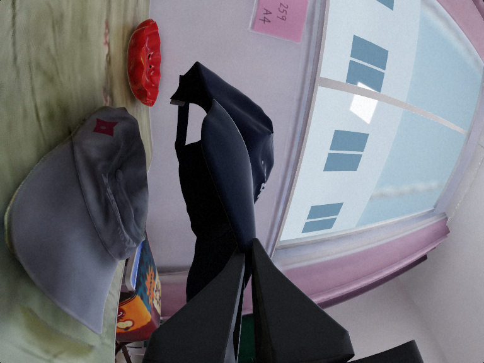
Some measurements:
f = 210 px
Q: how to center the jaws on the red fluted dish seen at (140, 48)? left or right, up or down, how much
A: Left 7.3 in, then up 6.6 in
Q: Compute the depth of the red fluted dish in camera coordinates.
A: Around 10.7 in
